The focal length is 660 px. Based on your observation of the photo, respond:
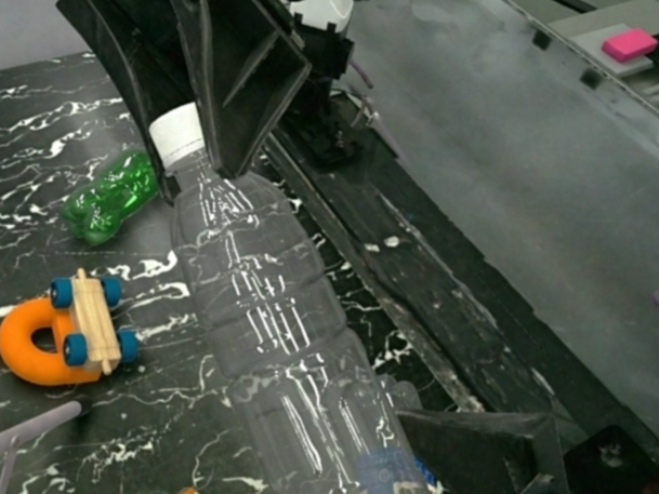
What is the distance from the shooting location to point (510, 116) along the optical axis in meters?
0.971

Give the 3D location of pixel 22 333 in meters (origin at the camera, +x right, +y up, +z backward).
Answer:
(-0.278, -0.078, -0.569)

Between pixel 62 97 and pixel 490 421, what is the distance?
28.29 inches

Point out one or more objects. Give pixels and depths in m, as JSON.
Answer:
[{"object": "pink block", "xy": [624, 48], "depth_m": 1.096}, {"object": "green plastic bottle", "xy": [110, 197], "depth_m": 0.667}, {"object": "clear plastic bottle", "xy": [234, 271], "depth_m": 0.259}, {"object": "colourful toy", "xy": [99, 347], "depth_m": 0.574}]

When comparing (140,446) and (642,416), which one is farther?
(642,416)

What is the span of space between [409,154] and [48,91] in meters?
0.486

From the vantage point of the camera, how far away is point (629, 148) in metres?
0.969

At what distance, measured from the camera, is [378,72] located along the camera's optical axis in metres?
0.985

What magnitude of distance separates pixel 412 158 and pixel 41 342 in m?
0.512

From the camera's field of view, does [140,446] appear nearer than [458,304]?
Yes

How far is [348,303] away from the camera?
707 millimetres

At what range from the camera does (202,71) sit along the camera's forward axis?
0.270m

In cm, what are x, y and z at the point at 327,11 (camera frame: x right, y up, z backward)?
(-0.3, 25.7, -71.5)

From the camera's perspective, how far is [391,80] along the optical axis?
0.978 metres

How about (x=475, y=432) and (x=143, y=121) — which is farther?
(x=475, y=432)

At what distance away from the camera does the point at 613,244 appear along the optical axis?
83.8 cm

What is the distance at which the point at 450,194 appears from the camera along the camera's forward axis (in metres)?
0.845

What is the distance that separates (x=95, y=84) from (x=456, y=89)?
0.518 metres
